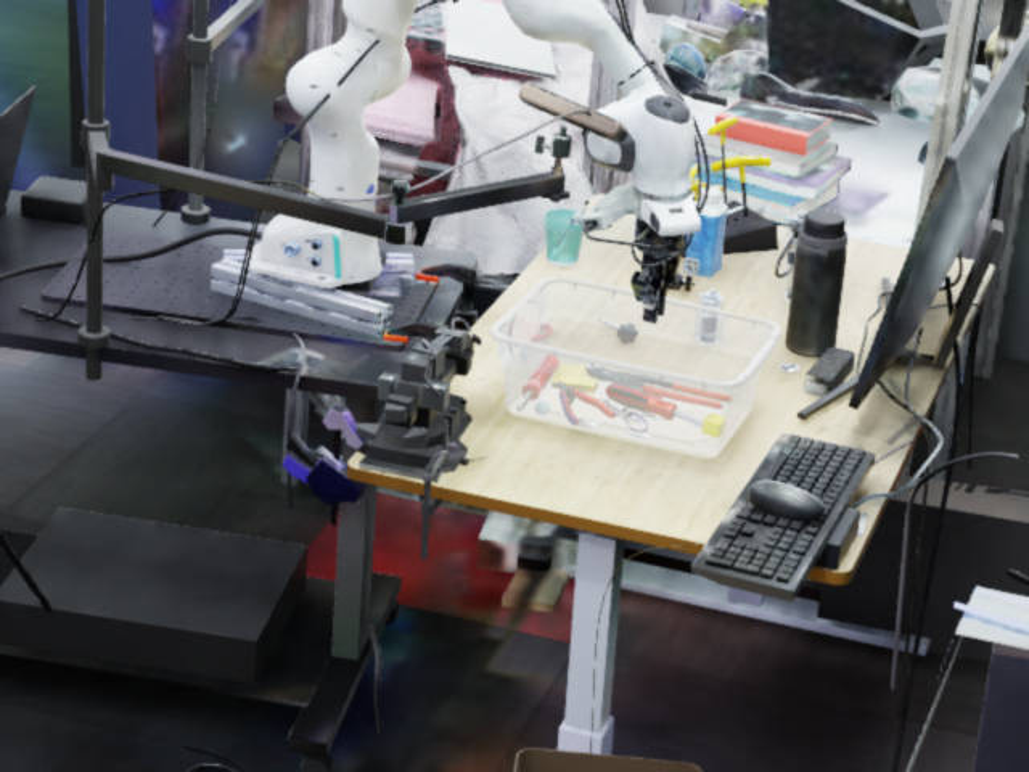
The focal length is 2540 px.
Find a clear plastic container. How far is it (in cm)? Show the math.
Location: (693, 367)
Edge pixels: (488, 334), (755, 393)
Apparent span = √((755 - 488)² + (393 - 334)²) = 273 px
Real span ≈ 41.5 cm
Depth = focal length · real span / apparent span = 2540 · 41.5 / 273 = 386.1 cm
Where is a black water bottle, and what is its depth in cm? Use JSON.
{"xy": [807, 293], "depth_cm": 406.7}
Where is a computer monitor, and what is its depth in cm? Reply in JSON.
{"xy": [934, 245], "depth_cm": 369.8}
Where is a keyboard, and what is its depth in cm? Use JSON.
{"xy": [766, 565], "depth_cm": 335.7}
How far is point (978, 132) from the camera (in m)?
3.754
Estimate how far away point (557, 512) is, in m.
3.597
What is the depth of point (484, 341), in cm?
410.2
